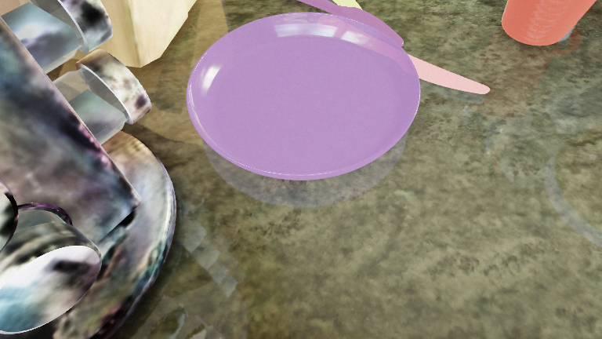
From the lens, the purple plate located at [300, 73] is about 12.4 in away.
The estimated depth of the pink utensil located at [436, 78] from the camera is 11.9 in.
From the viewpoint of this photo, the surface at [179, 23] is 13.8 in away.
